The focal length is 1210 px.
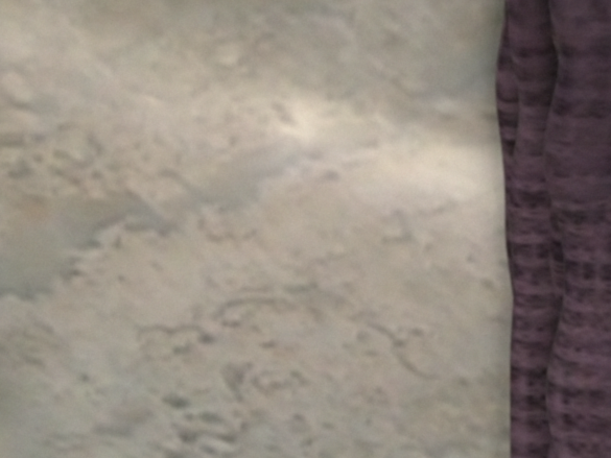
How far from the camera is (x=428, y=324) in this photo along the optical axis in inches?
5.08

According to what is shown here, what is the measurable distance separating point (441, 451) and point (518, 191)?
0.038 metres

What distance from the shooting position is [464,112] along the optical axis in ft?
0.387

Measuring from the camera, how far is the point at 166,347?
5.44 inches

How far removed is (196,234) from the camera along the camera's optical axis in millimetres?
131

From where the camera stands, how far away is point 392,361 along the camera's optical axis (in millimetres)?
132

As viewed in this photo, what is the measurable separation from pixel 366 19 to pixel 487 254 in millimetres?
27

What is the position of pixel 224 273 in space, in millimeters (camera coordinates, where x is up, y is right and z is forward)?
(-5, -9, 132)

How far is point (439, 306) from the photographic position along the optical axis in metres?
0.128

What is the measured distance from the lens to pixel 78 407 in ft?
0.474

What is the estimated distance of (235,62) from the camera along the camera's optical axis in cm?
12.1

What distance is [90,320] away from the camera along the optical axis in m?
0.139

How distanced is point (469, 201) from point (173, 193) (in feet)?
0.103

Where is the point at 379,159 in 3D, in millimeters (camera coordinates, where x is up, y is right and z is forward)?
(7, 8, 122)

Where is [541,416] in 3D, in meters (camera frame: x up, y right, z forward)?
(-0.019, 0.024, 0.122)
